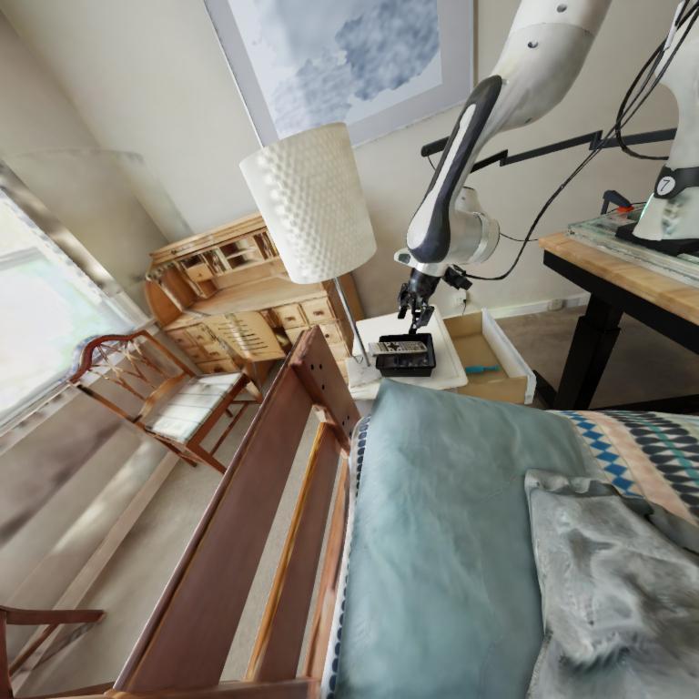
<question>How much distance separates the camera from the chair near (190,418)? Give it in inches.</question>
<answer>50.5 in.</answer>
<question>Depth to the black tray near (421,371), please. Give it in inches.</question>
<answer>27.6 in.</answer>
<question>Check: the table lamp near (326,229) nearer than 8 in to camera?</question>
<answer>No.</answer>
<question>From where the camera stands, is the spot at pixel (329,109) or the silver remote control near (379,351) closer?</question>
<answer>The silver remote control near (379,351).</answer>
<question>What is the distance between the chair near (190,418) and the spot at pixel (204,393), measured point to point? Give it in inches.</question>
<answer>6.8 in.</answer>
